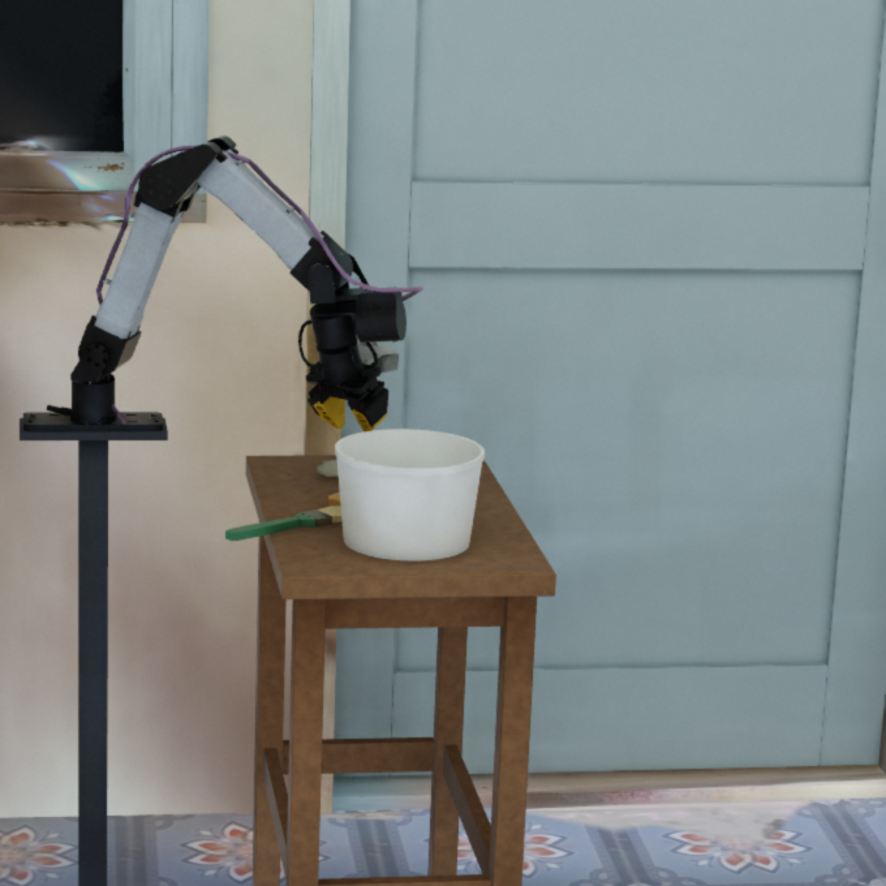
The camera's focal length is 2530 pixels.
| the paint brush located at 308,520 distance from viewpoint (metres) | 3.46 |
| the white tub located at 386,515 distance from viewpoint (metres) | 3.31 |
| line length the white tub located at 386,515 to the paint brush located at 308,520 (metres) | 0.18 |
| the white tub located at 386,515 width, estimated (metres) | 0.18 |
